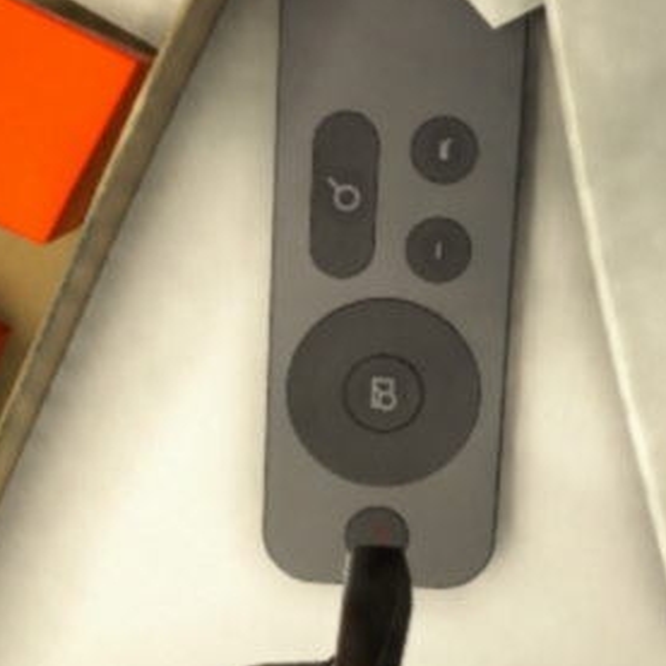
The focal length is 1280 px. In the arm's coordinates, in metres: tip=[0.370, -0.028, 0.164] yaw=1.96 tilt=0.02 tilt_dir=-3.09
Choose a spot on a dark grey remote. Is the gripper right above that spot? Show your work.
Dark grey remote: at (376, 265)
Where the gripper would land: (545, 408)
Gap right in the picture ≈ -0.037 m
Gap up in the picture ≈ 0.029 m
Picture right, in the arm's axes = (cos(yaw), sin(yaw)) = (cos(1.96), sin(1.96)) = (-0.379, 0.925)
Picture up, in the arm's axes = (-sin(yaw), cos(yaw)) = (-0.925, -0.379)
Move = gap right · picture right + gap up · picture up = -0.037 · (-0.379, 0.925) + 0.029 · (-0.925, -0.379) = (-0.013, -0.045) m
New position = tip + move = (0.370, -0.028) + (-0.013, -0.045) = (0.357, -0.073) m
Distance to move = √((-0.013)² + (-0.045)²) = 0.047 m
Lined up (within 0.02 m)? 0.047 ≥ 0.02, so no
